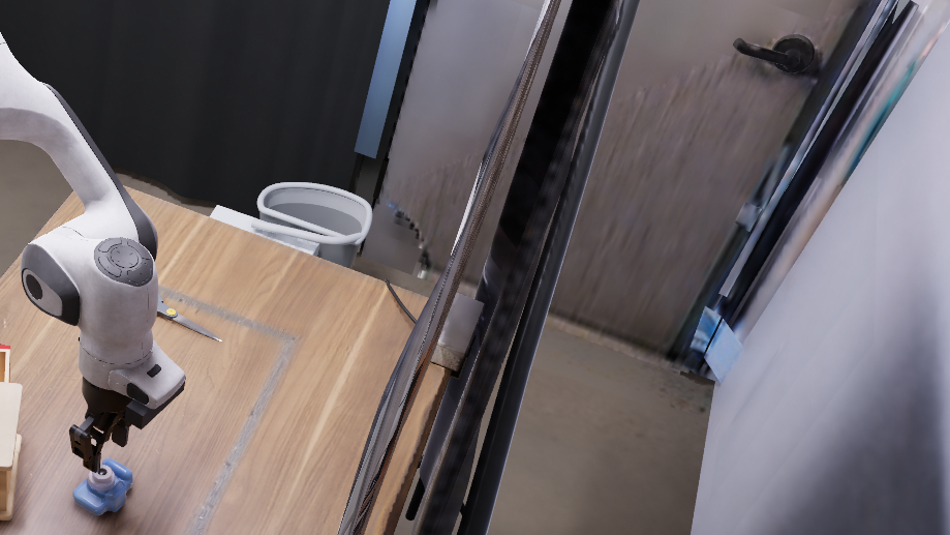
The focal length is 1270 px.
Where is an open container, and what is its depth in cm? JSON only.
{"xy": [317, 207], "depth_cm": 330.7}
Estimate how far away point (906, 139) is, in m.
2.692
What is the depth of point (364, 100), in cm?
323.5
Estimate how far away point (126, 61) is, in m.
3.369
